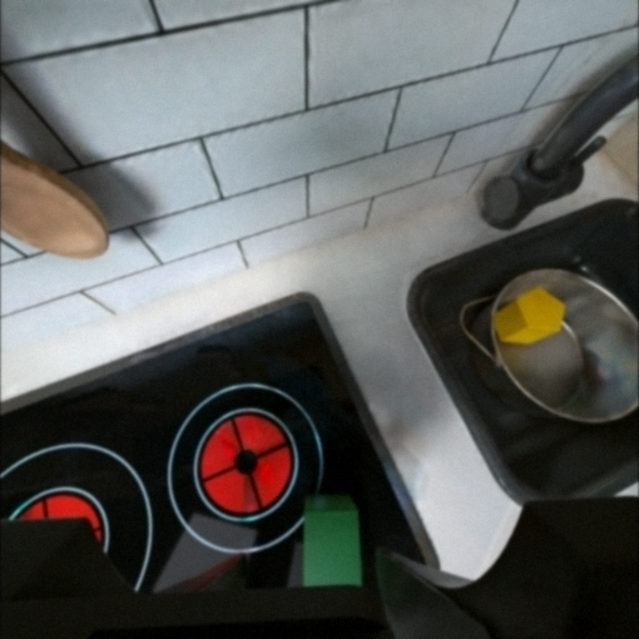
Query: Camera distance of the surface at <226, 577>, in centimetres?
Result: 10.2cm
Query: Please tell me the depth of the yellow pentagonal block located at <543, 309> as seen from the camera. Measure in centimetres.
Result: 25.4cm
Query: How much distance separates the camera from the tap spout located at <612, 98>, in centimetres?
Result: 16.7cm
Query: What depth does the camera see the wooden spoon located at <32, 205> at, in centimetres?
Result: 11.3cm
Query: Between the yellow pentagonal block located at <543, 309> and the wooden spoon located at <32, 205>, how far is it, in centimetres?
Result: 32.2cm
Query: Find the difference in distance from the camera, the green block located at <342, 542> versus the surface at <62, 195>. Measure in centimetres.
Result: 3.6cm
